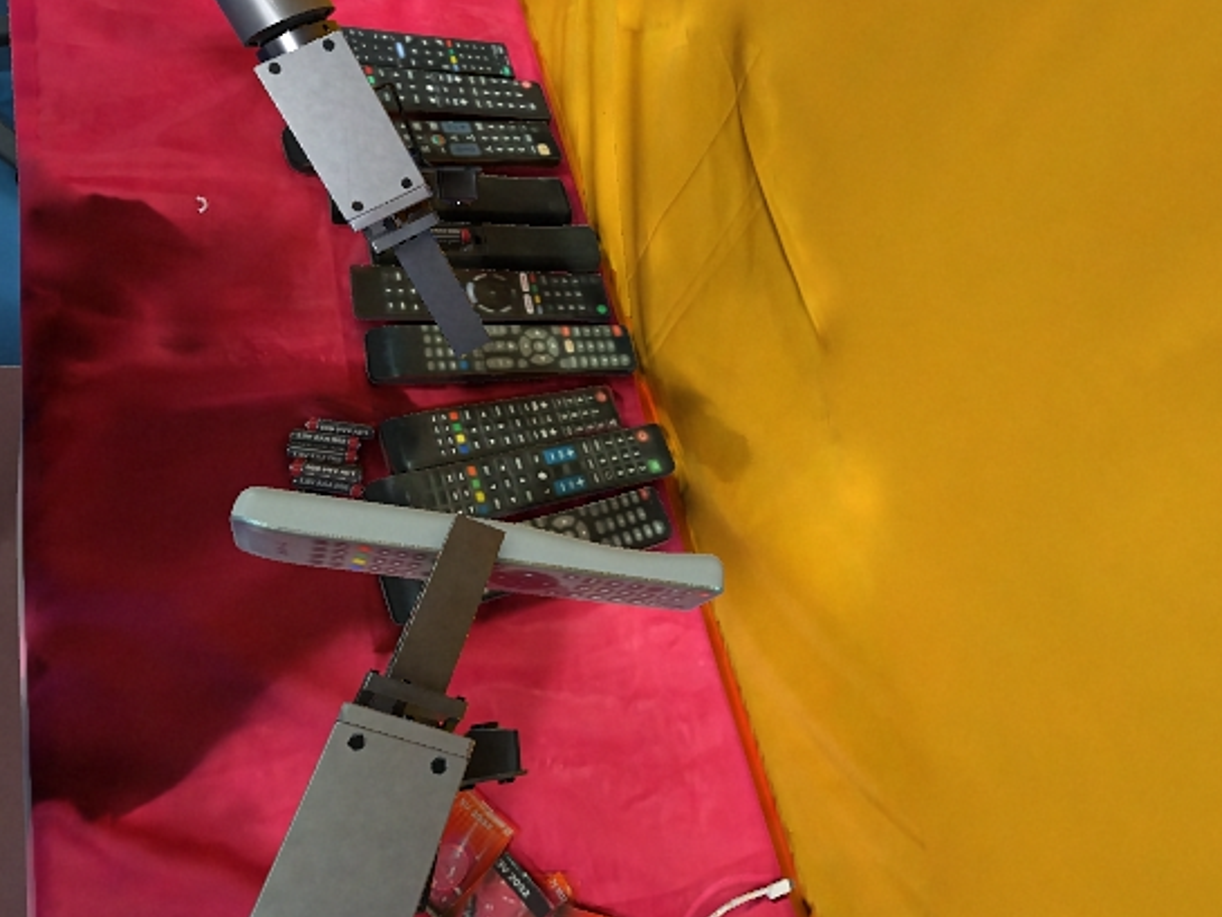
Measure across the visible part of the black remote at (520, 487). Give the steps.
Real size ≈ 4.6 cm
Edge pixels: (512, 450), (525, 510)
Apparent size = √((525 − 512)² + (510 − 450)²) = 61 px
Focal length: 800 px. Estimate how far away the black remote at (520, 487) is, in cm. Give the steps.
Distance = focal length × real size ÷ apparent size = 800 × 4.6 ÷ 61 = 60.3 cm
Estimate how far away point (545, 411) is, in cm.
61.2
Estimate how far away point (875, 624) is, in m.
0.491
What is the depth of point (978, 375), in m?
0.399
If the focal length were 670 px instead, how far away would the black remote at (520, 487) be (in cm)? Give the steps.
Distance = focal length × real size ÷ apparent size = 670 × 4.6 ÷ 61 = 50.5 cm
